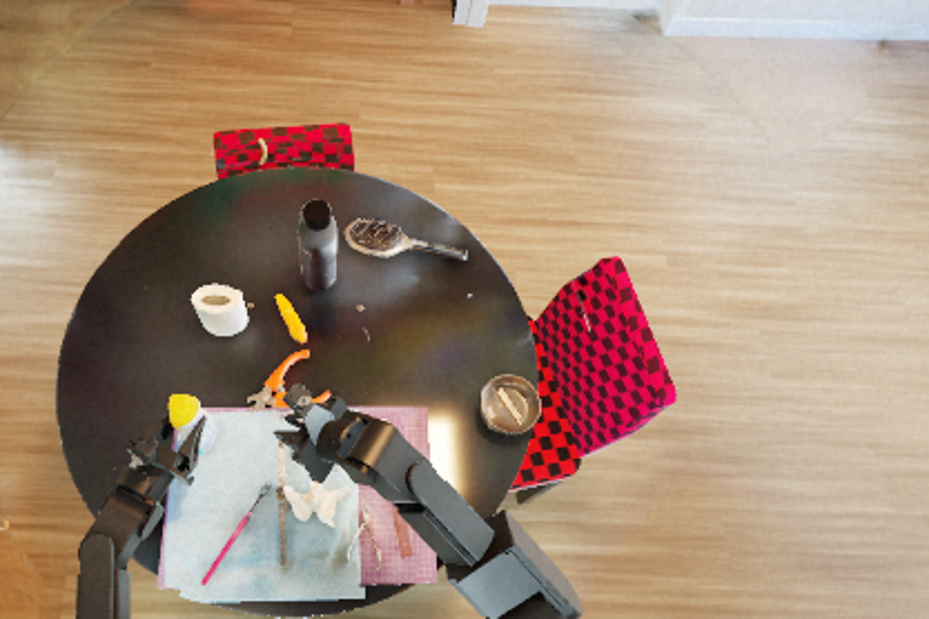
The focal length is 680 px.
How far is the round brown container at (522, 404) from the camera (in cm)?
120.6
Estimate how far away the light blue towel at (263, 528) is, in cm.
112.3
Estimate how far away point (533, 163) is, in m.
2.421
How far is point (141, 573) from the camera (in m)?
1.800
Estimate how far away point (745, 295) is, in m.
2.246
